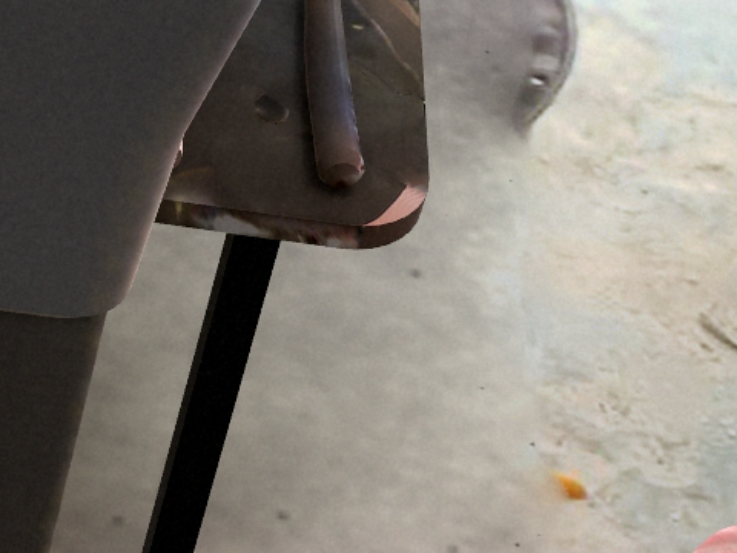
Which of the surface at <178, 62> or the hammer at <326, 77> is the shorter distance from the camera?
surface at <178, 62>
Give me the range from the camera to the surface at <54, 523>. [meters] No need to be exact.
2.8
At what distance from the camera does the surface at <54, 126> appear (meters)? No need to be exact.
2.5
Could you tell me how far apart the surface at <42, 79> and the hammer at <326, 77> really are (meters)? No need to be exact.
0.5
Please tell me the depth of the surface at <29, 535> as seen from the camera. [meters] No need to be exact.
2.8
Camera-to-surface at <138, 186> range (meters)? No need to be exact.
2.5
Say the depth of the surface at <42, 79>. [meters] No need to be exact.
2.5
Need depth of the surface at <158, 183> from the camera. [meters] No need to be exact.
2.6
